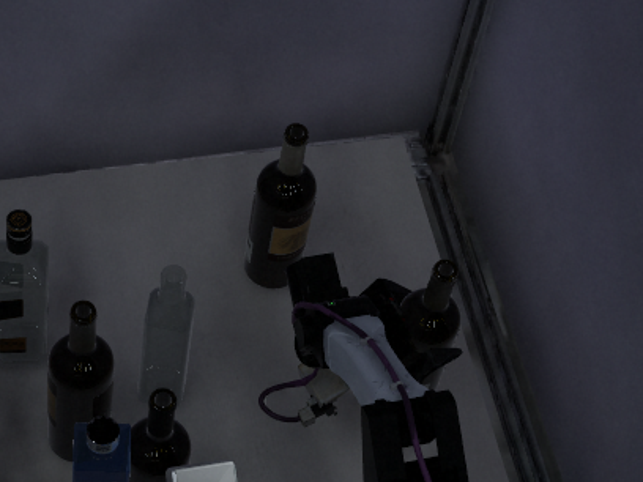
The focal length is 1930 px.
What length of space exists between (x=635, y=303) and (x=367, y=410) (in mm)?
411

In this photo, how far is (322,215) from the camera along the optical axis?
8.366 feet

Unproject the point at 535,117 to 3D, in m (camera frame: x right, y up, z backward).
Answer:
(0.261, 0.152, -2.359)

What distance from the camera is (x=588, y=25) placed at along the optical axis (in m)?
2.15

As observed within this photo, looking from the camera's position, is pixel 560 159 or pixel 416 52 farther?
pixel 416 52

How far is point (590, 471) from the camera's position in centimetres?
233.6

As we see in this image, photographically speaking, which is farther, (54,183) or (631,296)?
(54,183)

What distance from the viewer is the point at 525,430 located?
243.8 cm

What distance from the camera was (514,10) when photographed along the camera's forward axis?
7.807 feet

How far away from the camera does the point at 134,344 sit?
2.41 m

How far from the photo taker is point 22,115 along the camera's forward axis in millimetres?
2468

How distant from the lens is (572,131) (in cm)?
224.2

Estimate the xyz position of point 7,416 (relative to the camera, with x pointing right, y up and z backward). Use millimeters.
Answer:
(-378, -211, -2329)

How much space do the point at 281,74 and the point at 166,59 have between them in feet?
0.55

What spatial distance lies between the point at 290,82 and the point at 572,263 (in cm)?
48.0

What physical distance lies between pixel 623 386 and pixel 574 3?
439 mm

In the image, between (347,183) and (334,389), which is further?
(347,183)
